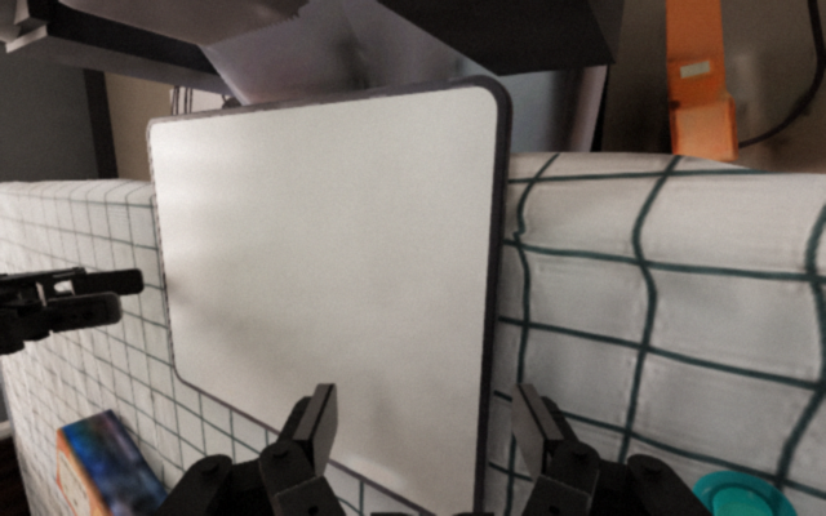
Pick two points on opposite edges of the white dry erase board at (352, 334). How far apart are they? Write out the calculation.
True size ≈ 22.8 cm
Edges: (326, 94), (370, 486)
Size in pixels = √((370 - 326)² + (486 - 94)²) = 394 px
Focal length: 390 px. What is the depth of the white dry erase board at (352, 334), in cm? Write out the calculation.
Distance from the camera = focal length × true size / size in pixels = 390 × 22.8 / 394 = 22.6 cm
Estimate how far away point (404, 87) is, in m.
0.18
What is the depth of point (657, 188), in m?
0.16
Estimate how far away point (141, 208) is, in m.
0.35
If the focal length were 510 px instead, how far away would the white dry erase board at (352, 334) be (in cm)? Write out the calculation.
Distance from the camera = focal length × true size / size in pixels = 510 × 22.8 / 394 = 29.5 cm
